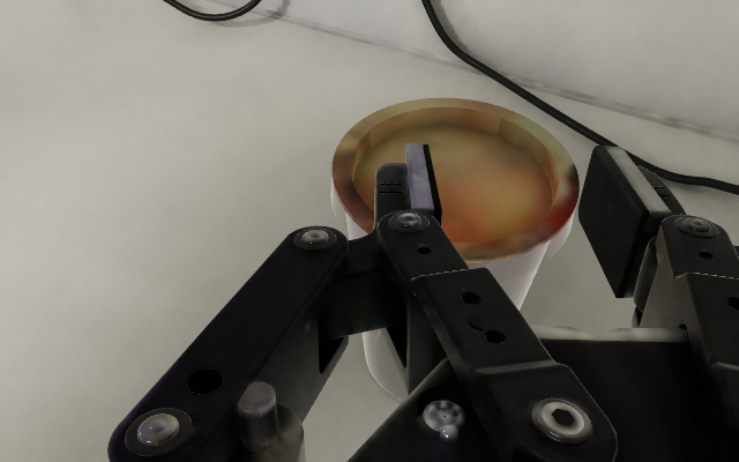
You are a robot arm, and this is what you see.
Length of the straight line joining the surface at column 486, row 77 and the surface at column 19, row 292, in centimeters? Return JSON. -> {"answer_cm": 39.8}
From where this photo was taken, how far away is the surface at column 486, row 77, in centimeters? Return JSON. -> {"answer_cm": 55.3}
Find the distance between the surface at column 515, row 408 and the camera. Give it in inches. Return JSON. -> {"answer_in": 2.8}
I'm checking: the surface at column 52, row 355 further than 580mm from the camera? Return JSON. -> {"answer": false}
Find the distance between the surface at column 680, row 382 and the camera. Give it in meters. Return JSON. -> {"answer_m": 0.088}
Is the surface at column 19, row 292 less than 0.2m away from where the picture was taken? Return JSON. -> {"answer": false}
